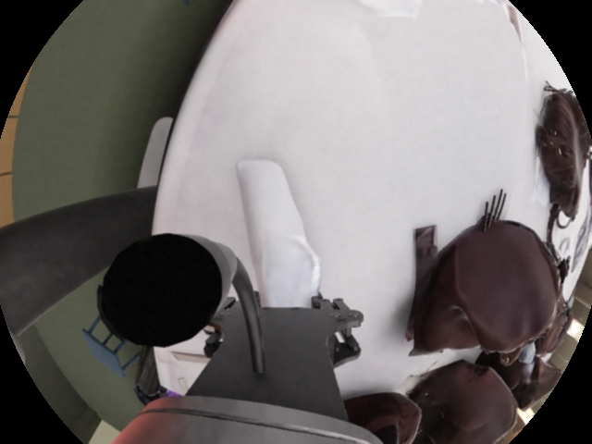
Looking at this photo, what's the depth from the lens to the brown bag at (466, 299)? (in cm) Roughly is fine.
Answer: Approximately 15cm.
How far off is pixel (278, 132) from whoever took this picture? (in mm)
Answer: 178mm, roughly.
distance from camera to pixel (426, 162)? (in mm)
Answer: 182mm.
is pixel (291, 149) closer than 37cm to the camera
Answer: Yes.
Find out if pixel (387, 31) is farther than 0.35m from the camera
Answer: No.
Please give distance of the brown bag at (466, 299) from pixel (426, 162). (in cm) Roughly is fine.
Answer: About 14cm apart.
